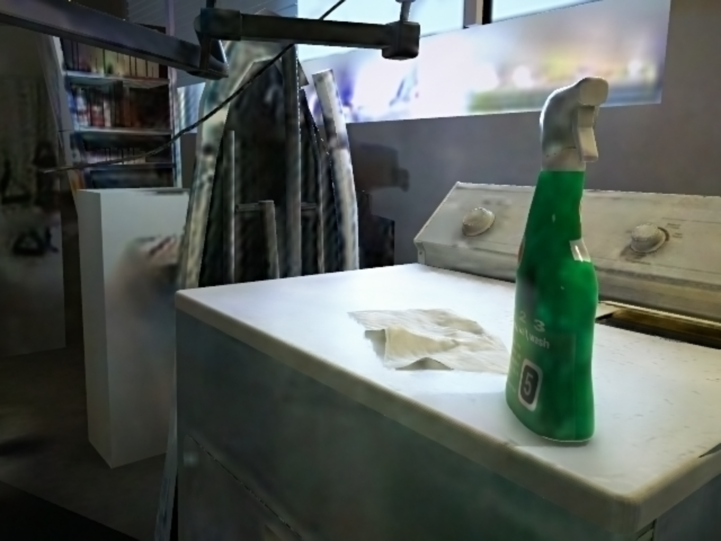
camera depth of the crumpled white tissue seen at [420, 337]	673 millimeters
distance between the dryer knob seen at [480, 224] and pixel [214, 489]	645 millimeters
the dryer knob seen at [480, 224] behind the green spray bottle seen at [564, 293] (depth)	688 millimeters
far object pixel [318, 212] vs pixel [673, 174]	pixel [318, 212]
